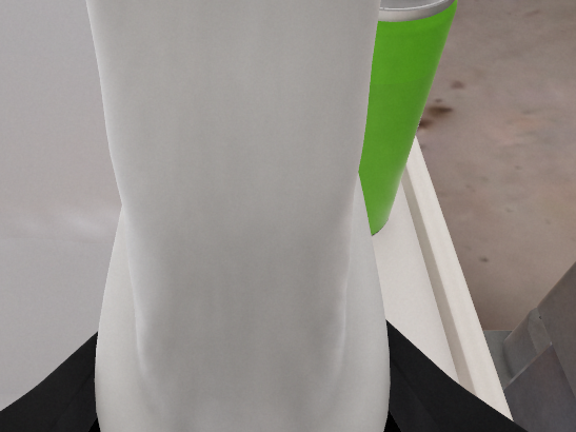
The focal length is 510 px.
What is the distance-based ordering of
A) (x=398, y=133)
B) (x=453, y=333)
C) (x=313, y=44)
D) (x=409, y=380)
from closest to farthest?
(x=313, y=44) < (x=409, y=380) < (x=398, y=133) < (x=453, y=333)

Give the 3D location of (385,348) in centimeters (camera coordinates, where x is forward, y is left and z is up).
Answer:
(8.4, -1.5, -2.1)

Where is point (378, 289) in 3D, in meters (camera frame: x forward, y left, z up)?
(0.089, -0.015, -0.012)

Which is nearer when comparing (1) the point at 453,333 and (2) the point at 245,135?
(2) the point at 245,135

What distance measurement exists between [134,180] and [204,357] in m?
0.02

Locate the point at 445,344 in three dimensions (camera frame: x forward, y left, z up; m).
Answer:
(0.287, -0.083, -0.068)

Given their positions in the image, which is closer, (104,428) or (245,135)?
(245,135)

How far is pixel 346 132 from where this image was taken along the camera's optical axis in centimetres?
4.1

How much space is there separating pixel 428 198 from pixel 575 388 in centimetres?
26.1

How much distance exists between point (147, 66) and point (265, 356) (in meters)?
0.03

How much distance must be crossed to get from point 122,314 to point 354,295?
0.04 meters

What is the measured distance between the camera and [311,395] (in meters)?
0.06

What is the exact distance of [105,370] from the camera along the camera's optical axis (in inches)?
2.98

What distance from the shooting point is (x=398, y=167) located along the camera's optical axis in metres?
0.28

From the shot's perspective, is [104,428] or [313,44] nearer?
[313,44]

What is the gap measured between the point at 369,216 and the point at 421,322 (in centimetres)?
6.5

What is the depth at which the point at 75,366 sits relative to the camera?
3.32 inches

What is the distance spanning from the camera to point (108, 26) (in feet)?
0.11

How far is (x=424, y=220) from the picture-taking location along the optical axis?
31.9cm

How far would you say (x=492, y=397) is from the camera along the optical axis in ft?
0.84

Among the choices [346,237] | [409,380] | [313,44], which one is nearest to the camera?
[313,44]

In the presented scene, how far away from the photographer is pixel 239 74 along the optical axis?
3.4 centimetres

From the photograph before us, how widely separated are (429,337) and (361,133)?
0.26 meters
